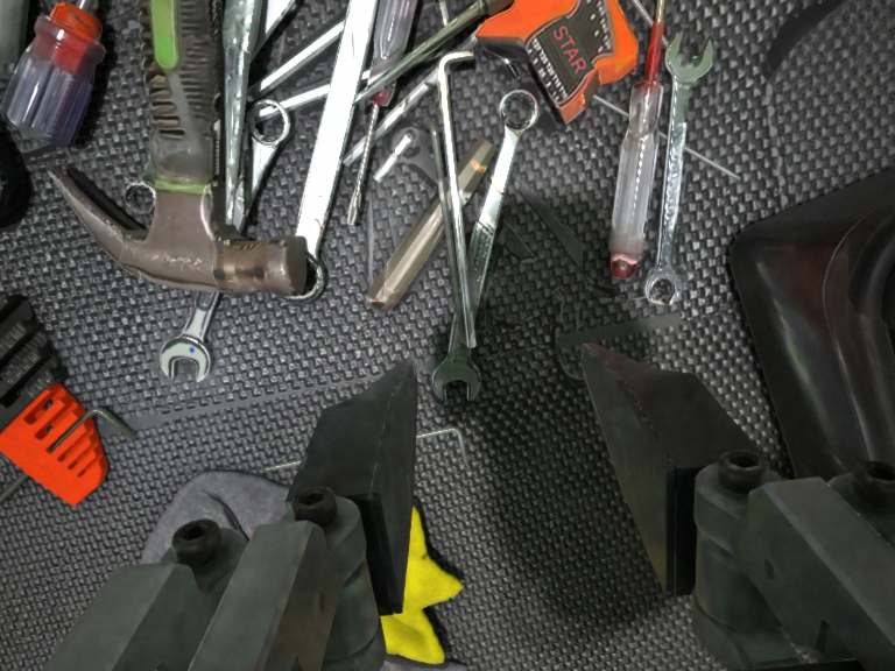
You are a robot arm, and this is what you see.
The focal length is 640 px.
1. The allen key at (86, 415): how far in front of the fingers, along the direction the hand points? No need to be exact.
5 inches
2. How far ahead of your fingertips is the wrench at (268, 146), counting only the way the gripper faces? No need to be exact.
6 inches
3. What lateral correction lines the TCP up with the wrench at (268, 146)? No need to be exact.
3 inches to the left
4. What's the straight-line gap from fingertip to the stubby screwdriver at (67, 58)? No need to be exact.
9 inches
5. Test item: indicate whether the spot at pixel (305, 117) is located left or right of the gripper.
Left
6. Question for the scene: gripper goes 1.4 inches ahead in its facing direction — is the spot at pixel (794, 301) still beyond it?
Yep
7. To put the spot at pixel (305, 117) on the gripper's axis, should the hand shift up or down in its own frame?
Up
